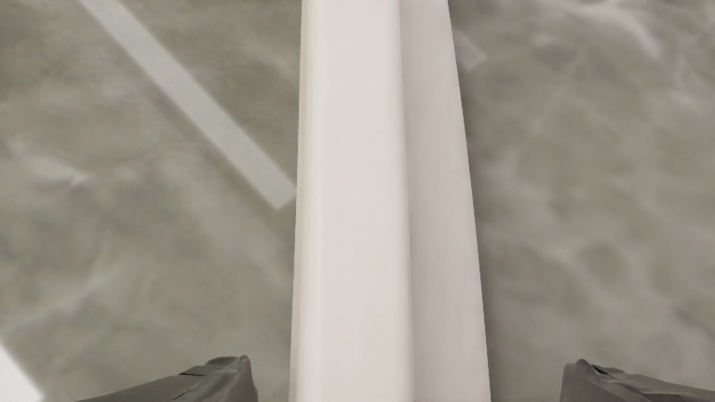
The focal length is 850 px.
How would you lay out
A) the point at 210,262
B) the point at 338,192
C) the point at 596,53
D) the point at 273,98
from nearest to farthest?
1. the point at 338,192
2. the point at 210,262
3. the point at 273,98
4. the point at 596,53

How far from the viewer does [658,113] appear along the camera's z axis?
228 millimetres

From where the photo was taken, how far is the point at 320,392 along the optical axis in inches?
3.32

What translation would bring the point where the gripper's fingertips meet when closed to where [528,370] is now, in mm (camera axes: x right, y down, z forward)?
(29, 20, 76)

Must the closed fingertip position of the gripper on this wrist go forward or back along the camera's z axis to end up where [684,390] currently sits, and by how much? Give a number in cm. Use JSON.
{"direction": "back", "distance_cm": 2.3}

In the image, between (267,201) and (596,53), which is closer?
(267,201)

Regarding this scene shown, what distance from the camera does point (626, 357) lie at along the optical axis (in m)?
0.19

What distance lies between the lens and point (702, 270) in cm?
20.7

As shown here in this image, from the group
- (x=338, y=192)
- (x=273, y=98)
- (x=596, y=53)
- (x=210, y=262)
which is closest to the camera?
(x=338, y=192)

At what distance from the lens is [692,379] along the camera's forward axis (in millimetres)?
191

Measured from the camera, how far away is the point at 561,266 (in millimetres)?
197

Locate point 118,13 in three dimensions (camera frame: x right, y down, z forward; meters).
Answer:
(-0.056, -0.044, 0.200)

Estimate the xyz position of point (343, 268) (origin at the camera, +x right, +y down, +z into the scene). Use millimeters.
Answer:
(-2, 7, 92)

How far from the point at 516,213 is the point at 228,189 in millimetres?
68

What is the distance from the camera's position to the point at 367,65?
0.11 metres

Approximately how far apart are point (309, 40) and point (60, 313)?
0.09m

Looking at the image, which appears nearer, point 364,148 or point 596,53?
point 364,148

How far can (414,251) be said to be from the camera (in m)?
0.16

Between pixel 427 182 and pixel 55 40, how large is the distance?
91mm

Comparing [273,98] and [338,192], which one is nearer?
[338,192]

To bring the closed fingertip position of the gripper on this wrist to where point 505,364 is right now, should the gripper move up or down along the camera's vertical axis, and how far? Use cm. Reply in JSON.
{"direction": "down", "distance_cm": 1.9}

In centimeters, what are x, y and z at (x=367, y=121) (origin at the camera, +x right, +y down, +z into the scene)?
(0.1, -1.0, 10.2)

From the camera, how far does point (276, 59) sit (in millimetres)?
205

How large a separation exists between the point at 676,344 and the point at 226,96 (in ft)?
0.39

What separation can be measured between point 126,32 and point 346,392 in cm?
13.7

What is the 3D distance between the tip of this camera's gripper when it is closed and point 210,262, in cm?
7.9

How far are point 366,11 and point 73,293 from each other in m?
0.09
